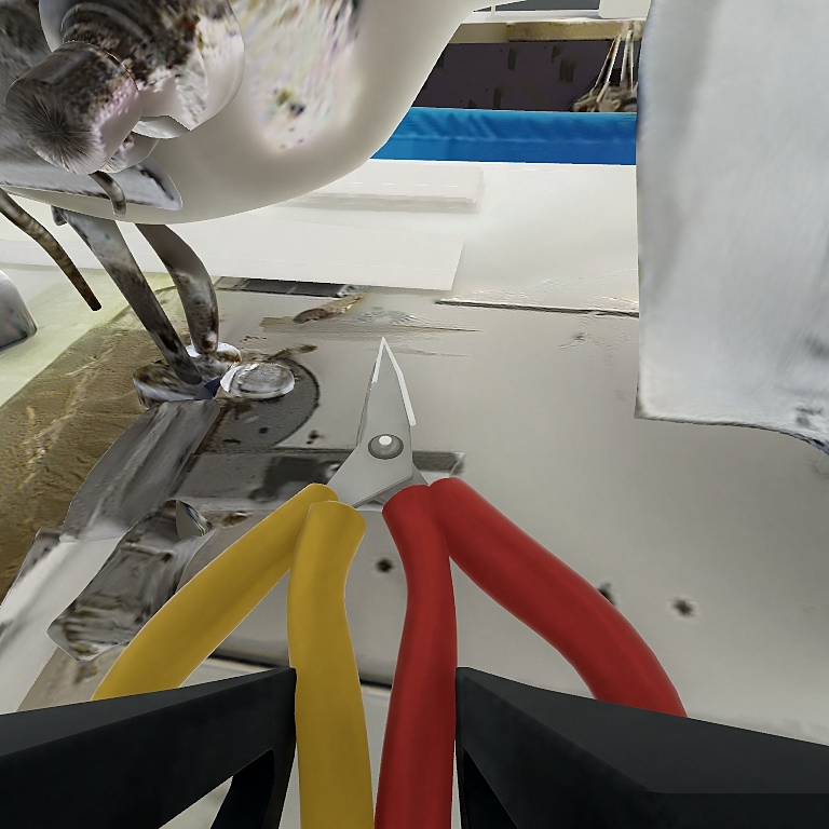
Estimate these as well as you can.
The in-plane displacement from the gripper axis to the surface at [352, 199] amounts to 1.4 in left and 8.0 in up.
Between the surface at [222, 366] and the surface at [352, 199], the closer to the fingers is the surface at [222, 366].
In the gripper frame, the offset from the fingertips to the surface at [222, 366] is 2.8 in left, 2.8 in up and 4.7 in forward.
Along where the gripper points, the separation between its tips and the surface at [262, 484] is 2.8 in.
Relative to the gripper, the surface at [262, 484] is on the left.
